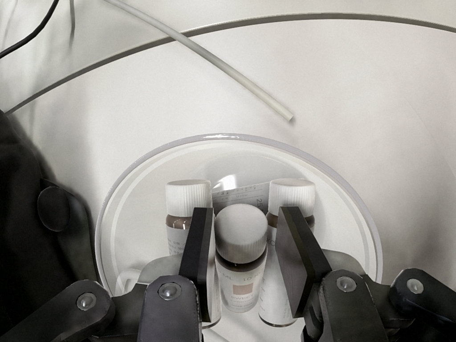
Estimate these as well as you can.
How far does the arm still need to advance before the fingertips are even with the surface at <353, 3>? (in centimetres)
6.9cm
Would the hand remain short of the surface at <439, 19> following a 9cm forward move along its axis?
no
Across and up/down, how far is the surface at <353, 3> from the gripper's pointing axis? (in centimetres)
right 7.8cm; up 12.0cm
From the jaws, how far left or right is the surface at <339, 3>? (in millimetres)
right 68mm
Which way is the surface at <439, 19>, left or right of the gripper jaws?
right
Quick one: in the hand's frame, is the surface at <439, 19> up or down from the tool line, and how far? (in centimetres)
up 12.9cm
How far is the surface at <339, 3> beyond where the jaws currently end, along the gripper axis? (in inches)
2.8in
